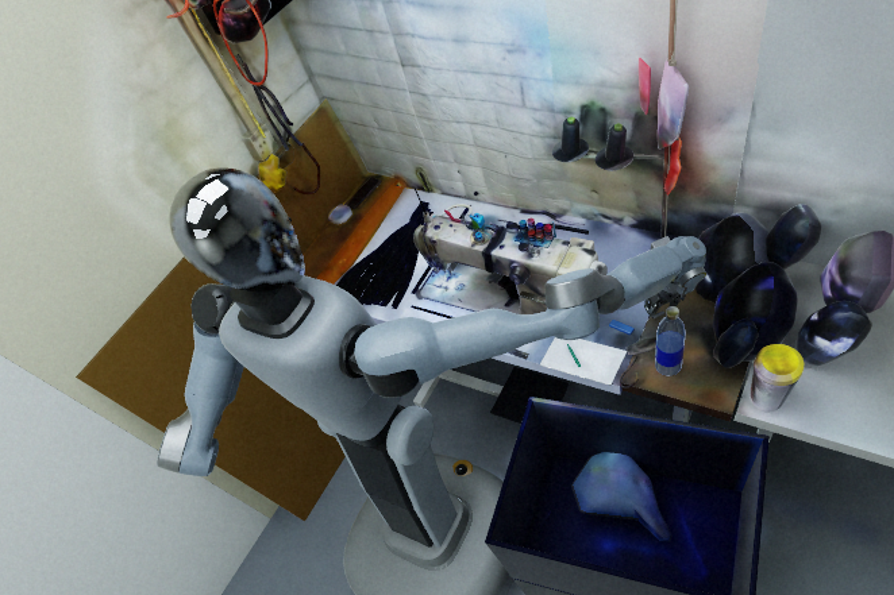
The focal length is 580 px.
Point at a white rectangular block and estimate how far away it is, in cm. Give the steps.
Location: (600, 369)
Edge pixels: (548, 348), (618, 368)
Size in the image = sqrt((618 - 548)**2 + (368 - 348)**2) = 73 px
Real size ~ 20.0 cm
Distance from the camera = focal length * real size / size in the image = 580 * 20.0 / 73 = 158.9 cm
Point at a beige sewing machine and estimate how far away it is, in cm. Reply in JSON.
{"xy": [469, 274], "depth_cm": 181.1}
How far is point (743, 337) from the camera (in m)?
1.343
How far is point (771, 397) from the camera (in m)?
1.308
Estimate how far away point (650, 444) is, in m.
1.608
